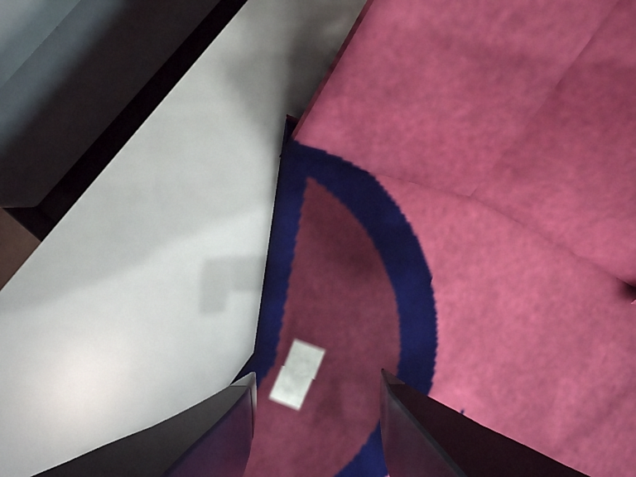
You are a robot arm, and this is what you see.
camera depth of point [341, 363]	18.0 centimeters
straight-line distance point [361, 137] to point [182, 441]	10.8 centimeters
measured distance point [341, 363] to point [327, 205]	5.6 centimeters
point [182, 441] distance from viewpoint	8.9 centimeters
closer to camera (point [38, 111] vs point [361, 137])	Point [361, 137]
